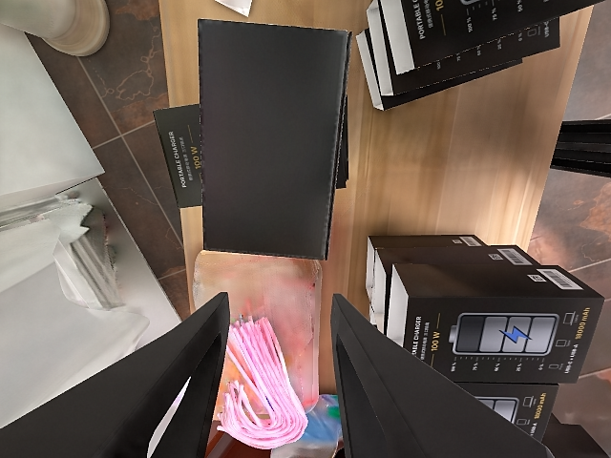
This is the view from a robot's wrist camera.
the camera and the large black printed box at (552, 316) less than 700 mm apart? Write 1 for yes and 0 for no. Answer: 1
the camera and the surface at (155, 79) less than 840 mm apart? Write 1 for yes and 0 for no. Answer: 0
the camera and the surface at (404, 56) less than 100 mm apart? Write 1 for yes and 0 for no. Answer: 0
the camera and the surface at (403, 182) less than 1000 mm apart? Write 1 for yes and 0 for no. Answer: 1
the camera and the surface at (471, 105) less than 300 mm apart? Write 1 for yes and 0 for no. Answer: 0
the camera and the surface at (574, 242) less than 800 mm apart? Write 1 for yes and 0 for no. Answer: 0
